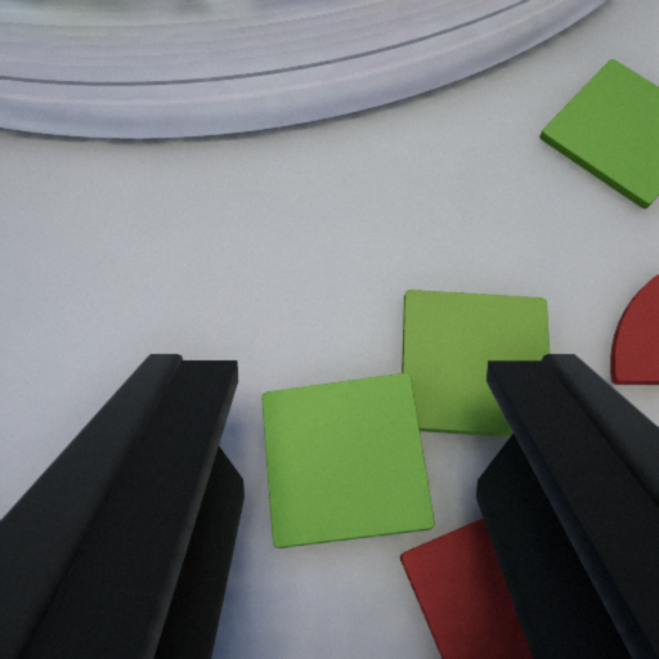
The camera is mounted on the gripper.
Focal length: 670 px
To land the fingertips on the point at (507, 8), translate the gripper 1.2in right, 2.3in up and 2.5in forward.
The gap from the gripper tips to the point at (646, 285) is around 2.6in.
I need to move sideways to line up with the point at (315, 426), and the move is 0.3in left.
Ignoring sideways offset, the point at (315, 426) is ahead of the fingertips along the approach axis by 0.7in.
